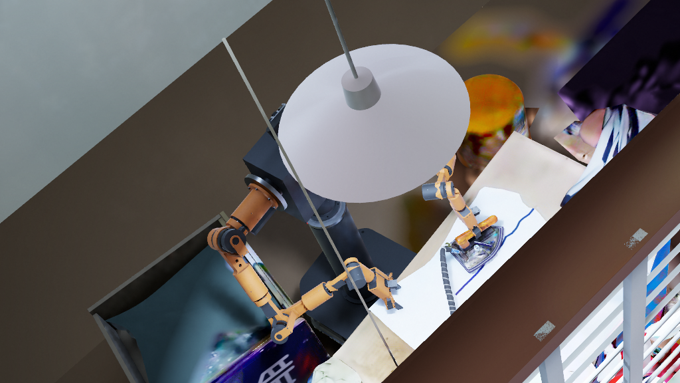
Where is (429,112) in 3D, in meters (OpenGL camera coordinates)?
(0.169, 0.148, -1.688)

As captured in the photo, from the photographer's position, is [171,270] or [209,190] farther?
[209,190]

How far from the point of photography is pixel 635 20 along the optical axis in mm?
3993

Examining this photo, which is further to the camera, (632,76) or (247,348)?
(632,76)

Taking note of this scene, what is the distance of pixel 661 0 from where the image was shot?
13.123 feet

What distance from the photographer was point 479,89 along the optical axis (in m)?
3.993

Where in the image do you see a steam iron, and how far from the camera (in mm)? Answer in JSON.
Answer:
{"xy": [485, 251], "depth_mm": 3214}

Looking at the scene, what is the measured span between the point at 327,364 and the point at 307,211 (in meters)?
0.571

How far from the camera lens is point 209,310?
3319 millimetres

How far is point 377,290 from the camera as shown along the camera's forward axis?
3118 millimetres

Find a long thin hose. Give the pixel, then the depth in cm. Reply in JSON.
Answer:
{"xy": [452, 307], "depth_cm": 301.5}

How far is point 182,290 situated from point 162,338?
203 millimetres

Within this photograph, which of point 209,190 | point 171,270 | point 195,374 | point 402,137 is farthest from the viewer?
point 209,190

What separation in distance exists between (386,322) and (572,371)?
672 millimetres

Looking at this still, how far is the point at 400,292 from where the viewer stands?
3.283 meters

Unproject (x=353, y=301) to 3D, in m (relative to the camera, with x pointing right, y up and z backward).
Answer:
(0.056, -0.455, -3.713)

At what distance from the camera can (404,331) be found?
319.4 centimetres

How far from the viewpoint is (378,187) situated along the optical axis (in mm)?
1659

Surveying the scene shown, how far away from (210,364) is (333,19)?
6.485 feet
